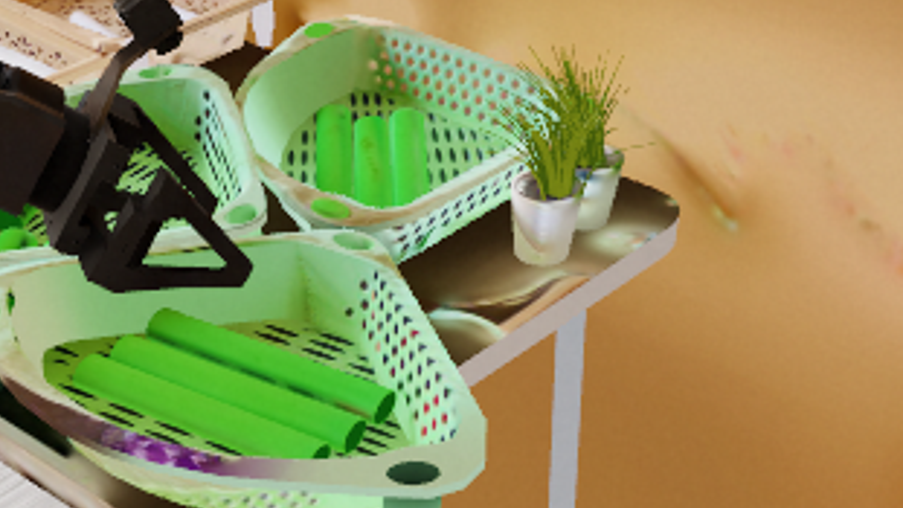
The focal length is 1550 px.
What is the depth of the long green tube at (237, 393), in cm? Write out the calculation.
Actual size ~ 19.1 cm
Edges: (113, 348), (362, 439)
Size in pixels = sqrt((362 - 113)**2 + (439 - 348)**2) = 265 px
Depth = focal length * actual size / size in pixels = 1550 * 19.1 / 265 = 111.7 cm
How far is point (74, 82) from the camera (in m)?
1.416
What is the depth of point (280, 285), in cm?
114.0
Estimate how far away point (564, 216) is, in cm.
117.0
